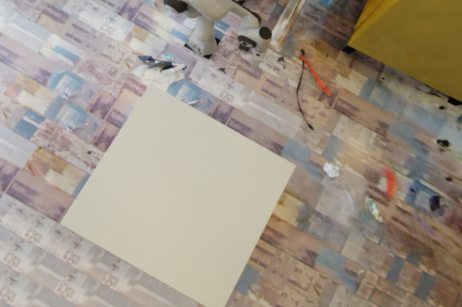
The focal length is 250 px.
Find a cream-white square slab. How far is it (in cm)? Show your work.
Pixel: (197, 189)
Edge pixels: (105, 153), (258, 240)
Span in the image = sqrt((258 - 105)^2 + (240 - 153)^2) = 176 px
Real span: about 62.9 cm
Depth = focal length * real span / span in the image = 250 * 62.9 / 176 = 89.3 cm
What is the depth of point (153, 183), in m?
0.891
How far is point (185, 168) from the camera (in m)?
0.906
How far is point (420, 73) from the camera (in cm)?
169.1
